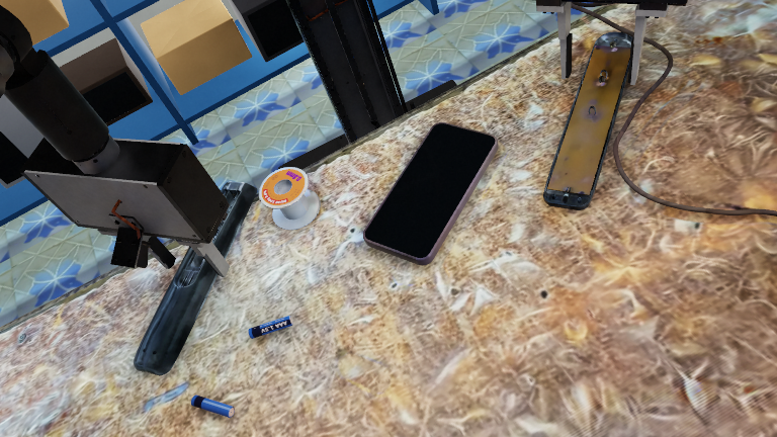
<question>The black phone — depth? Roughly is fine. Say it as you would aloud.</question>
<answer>Sixty-eight centimetres</answer>
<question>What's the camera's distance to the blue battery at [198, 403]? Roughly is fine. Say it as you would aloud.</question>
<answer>Sixty-one centimetres</answer>
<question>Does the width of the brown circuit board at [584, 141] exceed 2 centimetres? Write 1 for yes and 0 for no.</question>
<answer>1</answer>
